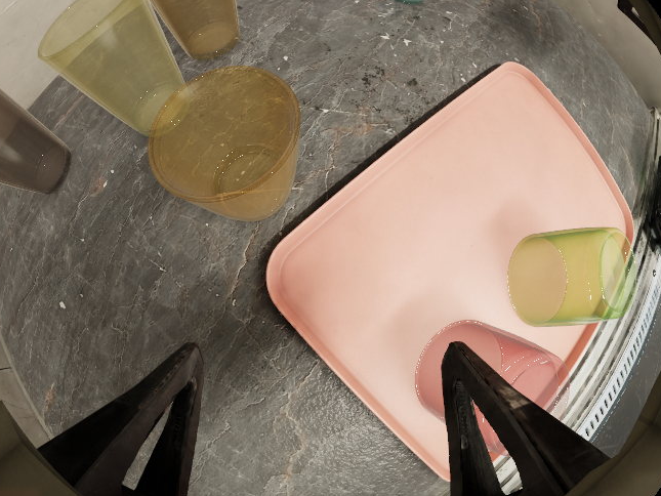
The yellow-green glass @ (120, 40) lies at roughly 0.109 m from the camera.
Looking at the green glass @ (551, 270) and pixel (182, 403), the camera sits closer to pixel (182, 403).
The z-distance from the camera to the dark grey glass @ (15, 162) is 0.138 m.
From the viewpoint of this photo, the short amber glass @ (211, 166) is 0.203 m away.
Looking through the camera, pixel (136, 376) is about 0.193 m away.
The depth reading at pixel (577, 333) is 0.212 m.
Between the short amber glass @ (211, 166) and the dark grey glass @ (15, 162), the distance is 0.199 m.
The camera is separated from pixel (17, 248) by 0.199 m.
